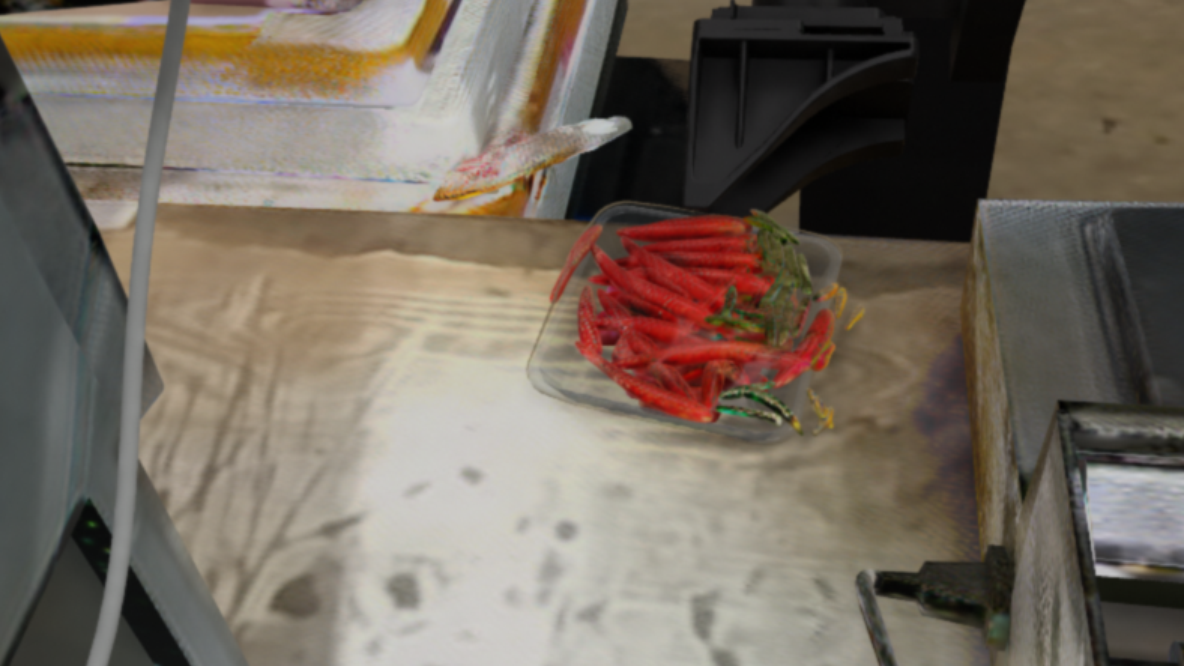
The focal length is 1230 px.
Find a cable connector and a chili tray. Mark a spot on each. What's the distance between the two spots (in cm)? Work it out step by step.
Cable connector: pixel (974, 590), depth ≈ 40.6 cm
Chili tray: pixel (687, 337), depth ≈ 52.2 cm
Gap in the image plane ≈ 10.6 cm
Depth gap = 52.2 - 40.6 = 11.6 cm
Straight-line distance = √(gap in the image plane² + depth gap²) = √(10.6² + 11.6²) = 15.7 cm
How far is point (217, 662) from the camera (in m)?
0.348
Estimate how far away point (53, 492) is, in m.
0.261
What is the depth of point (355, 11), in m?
0.651
